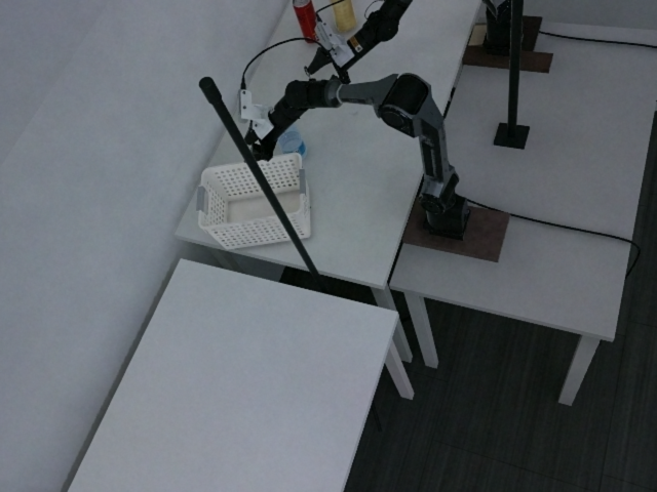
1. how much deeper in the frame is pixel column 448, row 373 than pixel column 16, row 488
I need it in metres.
0.74 m
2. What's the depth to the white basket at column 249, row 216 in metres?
1.66 m
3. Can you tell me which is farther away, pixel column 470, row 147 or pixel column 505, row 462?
pixel column 505, row 462
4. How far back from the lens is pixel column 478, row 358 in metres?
2.09 m
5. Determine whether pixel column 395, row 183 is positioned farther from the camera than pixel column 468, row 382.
no
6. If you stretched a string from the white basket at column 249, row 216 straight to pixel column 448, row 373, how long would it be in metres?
0.90 m
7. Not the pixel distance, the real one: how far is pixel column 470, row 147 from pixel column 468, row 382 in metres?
0.82 m
